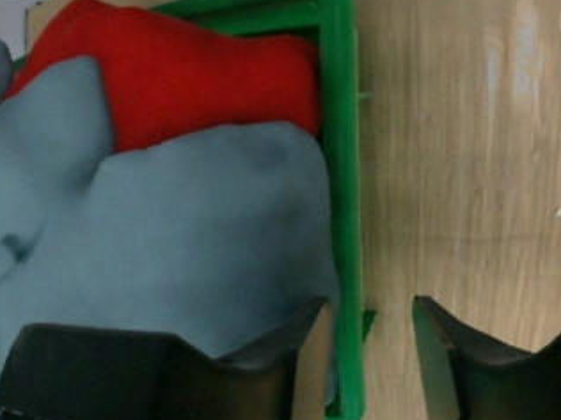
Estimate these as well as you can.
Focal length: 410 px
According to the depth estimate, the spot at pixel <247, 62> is 15.1 cm from the camera.
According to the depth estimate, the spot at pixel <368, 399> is 28.3 cm from the camera.
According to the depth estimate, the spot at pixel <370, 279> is 25.0 cm from the camera.
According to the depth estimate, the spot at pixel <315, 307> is 12.8 cm from the camera.
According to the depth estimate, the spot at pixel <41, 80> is 13.3 cm from the camera.
